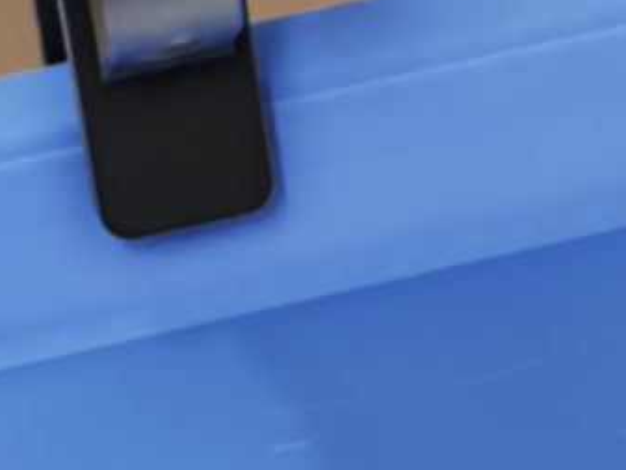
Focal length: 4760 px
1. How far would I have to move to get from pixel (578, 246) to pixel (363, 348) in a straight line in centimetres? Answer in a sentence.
As the crow flies, pixel (578, 246) to pixel (363, 348) is 3.2 cm.
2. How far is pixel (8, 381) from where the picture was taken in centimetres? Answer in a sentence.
From the look of it, pixel (8, 381) is 58.0 cm from the camera.
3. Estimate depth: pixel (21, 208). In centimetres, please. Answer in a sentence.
The depth of pixel (21, 208) is 58.0 cm.
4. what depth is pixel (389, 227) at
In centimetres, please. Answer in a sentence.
The distance from the camera to pixel (389, 227) comes out to 59.2 cm.
